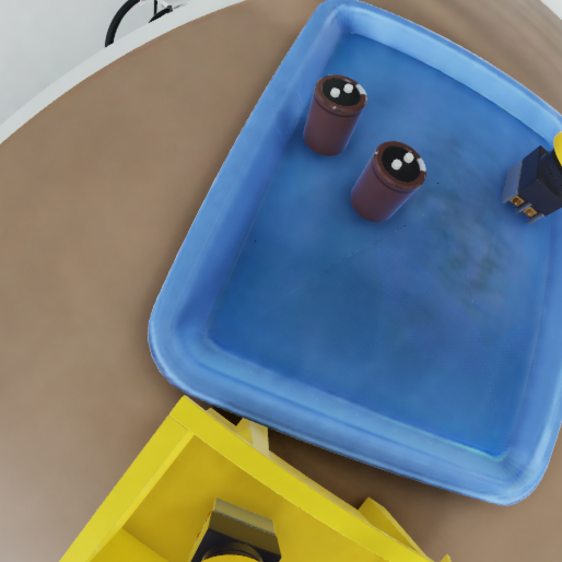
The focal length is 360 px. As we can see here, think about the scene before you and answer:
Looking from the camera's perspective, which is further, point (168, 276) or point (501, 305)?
point (501, 305)

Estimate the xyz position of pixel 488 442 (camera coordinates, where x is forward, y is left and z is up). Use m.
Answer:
(0.193, -0.138, -0.099)

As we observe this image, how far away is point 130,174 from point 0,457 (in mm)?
204

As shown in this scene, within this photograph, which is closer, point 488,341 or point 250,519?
point 250,519

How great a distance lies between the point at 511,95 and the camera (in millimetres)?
254

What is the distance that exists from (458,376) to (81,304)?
233 mm

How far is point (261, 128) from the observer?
0.656ft

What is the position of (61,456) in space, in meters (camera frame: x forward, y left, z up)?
(0.167, 0.129, -0.101)

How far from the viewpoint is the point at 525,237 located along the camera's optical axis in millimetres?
232

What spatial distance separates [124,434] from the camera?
0.175 metres

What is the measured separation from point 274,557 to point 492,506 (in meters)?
0.165

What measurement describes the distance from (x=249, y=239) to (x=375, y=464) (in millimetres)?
139

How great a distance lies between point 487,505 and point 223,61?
0.372 metres

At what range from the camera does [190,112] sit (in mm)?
228

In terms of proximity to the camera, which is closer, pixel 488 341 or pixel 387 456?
pixel 387 456

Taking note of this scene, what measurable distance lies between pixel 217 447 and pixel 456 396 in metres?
0.158

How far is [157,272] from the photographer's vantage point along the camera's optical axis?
0.199 m

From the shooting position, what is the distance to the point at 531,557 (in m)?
0.179

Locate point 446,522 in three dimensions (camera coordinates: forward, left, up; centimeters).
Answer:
(18.2, -11.3, -15.1)

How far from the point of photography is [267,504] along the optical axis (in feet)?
0.563

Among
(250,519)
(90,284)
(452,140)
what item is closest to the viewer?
(250,519)

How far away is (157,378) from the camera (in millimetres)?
185

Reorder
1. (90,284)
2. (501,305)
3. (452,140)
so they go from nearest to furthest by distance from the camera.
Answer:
(90,284) → (501,305) → (452,140)
